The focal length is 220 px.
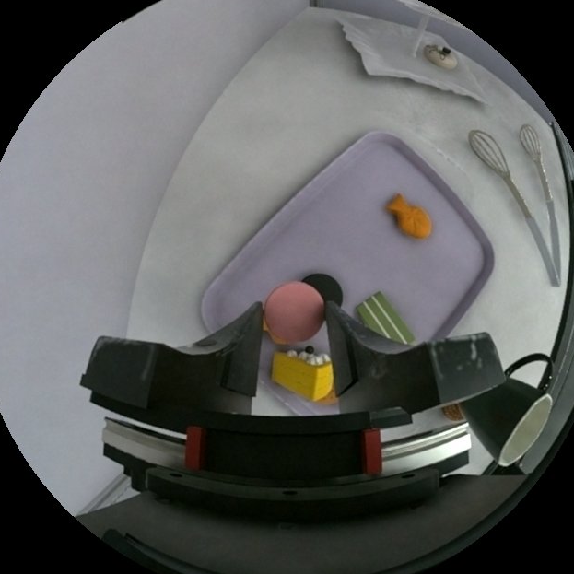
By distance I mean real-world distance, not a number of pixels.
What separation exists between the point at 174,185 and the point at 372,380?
0.960ft

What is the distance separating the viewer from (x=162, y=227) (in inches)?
9.34

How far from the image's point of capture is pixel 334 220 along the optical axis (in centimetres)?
21.2

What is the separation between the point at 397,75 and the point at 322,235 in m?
0.275

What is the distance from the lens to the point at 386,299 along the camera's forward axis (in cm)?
20.0

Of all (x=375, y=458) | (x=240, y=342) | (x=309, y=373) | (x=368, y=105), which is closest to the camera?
(x=375, y=458)

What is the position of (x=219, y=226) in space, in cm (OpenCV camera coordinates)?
(-7.5, -6.8, 22.8)

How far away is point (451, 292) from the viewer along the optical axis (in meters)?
0.199

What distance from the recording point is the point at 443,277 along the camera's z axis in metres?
0.199

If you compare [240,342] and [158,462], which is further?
[240,342]

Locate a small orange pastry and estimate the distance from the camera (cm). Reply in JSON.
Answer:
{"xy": [405, 216], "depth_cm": 19.0}

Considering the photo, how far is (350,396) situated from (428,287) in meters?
0.176

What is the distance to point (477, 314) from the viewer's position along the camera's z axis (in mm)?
196

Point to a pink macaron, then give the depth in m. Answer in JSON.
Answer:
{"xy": [297, 307], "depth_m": 0.152}

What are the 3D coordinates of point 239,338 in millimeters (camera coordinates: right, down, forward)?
(-20, 21, 86)

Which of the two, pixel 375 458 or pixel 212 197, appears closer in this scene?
pixel 375 458

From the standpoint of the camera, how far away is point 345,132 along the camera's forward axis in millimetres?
208

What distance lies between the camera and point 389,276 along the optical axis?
20.7cm

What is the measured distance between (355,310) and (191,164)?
26.6cm
